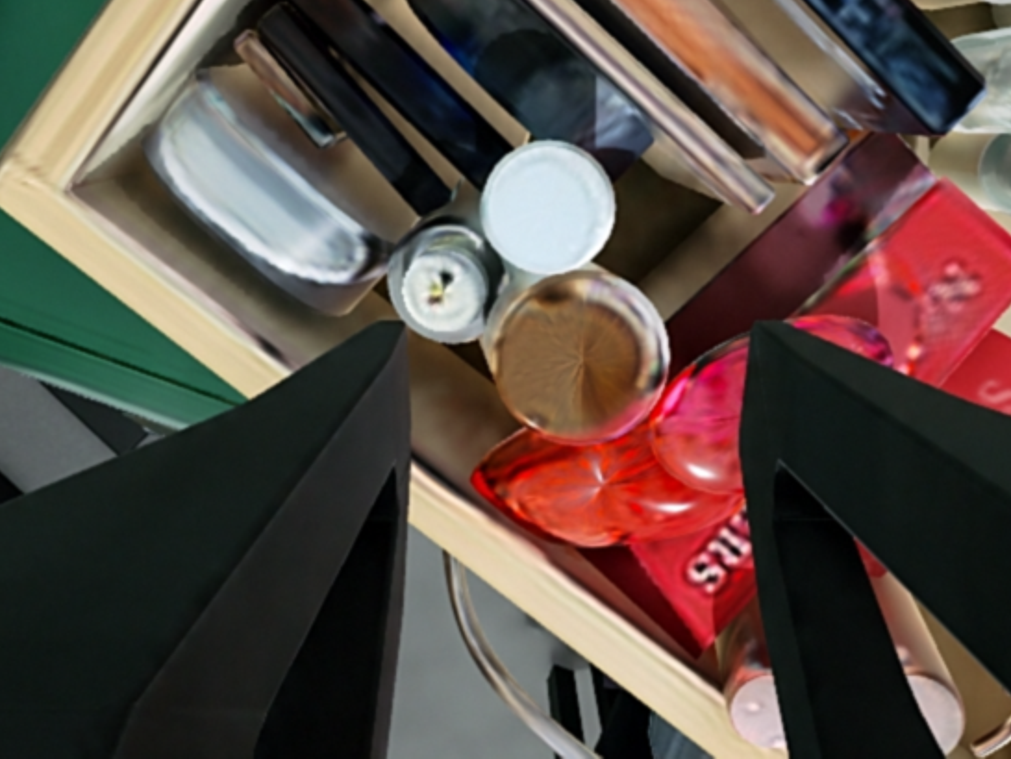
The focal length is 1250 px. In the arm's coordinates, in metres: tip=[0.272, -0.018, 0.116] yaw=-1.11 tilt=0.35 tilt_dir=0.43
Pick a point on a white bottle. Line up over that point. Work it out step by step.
White bottle: pixel (534, 219)
Spot straight below the gripper: (548, 291)
Error right in the picture ≈ -0.002 m
Error up in the picture ≈ 0.009 m
Picture right, in the arm's axes = (cos(yaw), sin(yaw)) = (cos(-1.11), sin(-1.11)) = (0.445, -0.896)
Picture up, in the arm's axes = (-sin(yaw), cos(yaw)) = (0.896, 0.445)
Move = error right × picture right + error up × picture up = -0.002 × (0.445, -0.896) + 0.009 × (0.896, 0.445) = (0.007, 0.006) m
New position = tip + move = (0.272, -0.018) + (0.007, 0.006) = (0.279, -0.012) m
Distance to move = √(0.007² + 0.006²) = 0.009 m
Lined up before moving (within 0.02 m)? 0.009 < 0.02, so yes
